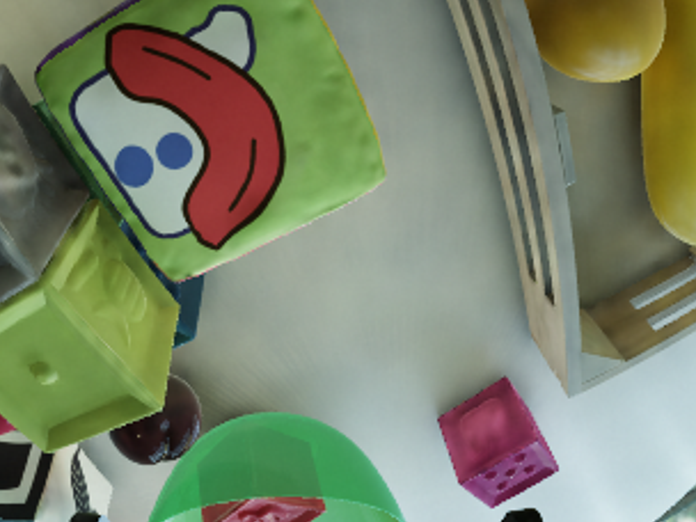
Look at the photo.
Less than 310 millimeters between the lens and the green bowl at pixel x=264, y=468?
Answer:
Yes.
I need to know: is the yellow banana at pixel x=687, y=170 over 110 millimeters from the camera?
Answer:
Yes.
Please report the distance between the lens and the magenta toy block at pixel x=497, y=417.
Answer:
296 millimeters from the camera.
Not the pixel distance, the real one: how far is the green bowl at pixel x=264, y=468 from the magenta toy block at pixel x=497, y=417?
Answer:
Around 152 millimeters.
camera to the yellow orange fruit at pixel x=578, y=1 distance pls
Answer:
149 millimeters from the camera.
